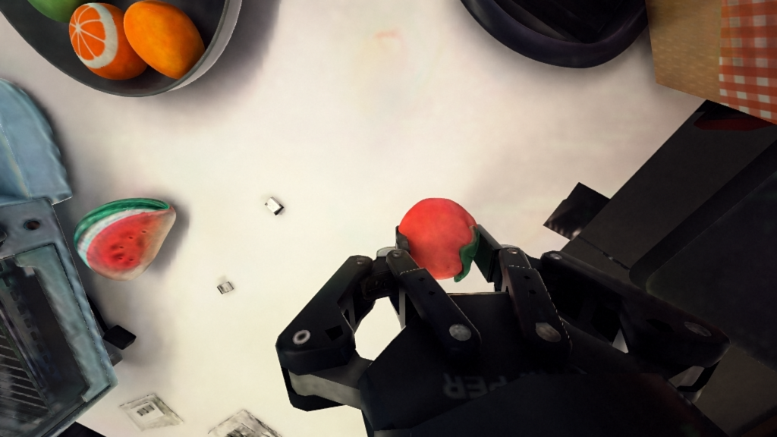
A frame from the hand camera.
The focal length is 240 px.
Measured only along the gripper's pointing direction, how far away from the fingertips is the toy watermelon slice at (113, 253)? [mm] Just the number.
87
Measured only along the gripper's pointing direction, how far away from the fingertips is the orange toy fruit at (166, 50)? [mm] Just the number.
81
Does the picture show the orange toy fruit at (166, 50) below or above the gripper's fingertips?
above
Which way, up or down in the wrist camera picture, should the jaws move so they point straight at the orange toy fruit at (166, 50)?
up
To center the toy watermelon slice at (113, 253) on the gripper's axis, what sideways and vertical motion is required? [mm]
left by 344 / down by 62
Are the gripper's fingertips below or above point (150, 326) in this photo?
above
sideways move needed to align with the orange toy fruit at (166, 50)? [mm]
left by 216
